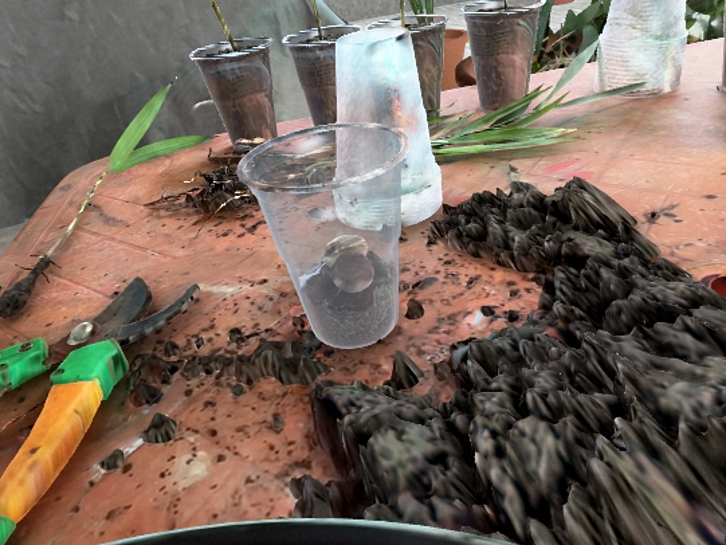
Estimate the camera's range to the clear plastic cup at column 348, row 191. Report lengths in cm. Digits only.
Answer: 21.0
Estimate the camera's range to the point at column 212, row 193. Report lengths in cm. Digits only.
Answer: 44.5
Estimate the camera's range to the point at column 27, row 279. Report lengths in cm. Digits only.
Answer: 35.0
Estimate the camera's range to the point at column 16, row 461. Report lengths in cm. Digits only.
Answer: 21.3
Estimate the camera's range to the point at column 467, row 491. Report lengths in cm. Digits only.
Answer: 18.3
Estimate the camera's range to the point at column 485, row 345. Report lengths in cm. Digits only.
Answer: 22.7
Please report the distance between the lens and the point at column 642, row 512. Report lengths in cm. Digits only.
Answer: 16.0
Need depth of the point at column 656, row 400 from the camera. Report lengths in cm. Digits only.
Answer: 18.2
